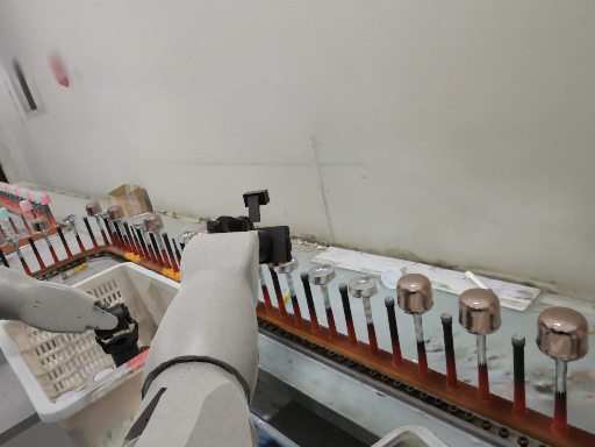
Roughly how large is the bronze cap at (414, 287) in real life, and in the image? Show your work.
Actual size: about 5.7 cm
Endpoints: (414, 273), (414, 311)
Apparent size = 311 - 273 = 38 px
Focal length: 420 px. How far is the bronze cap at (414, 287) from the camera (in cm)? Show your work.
Depth = focal length * actual size / apparent size = 420 * 5.7 / 38 = 63.0 cm
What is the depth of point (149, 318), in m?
1.211
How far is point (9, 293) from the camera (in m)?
0.816
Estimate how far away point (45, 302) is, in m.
0.835
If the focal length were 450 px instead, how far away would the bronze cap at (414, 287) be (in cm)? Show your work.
Depth = focal length * actual size / apparent size = 450 * 5.7 / 38 = 67.5 cm
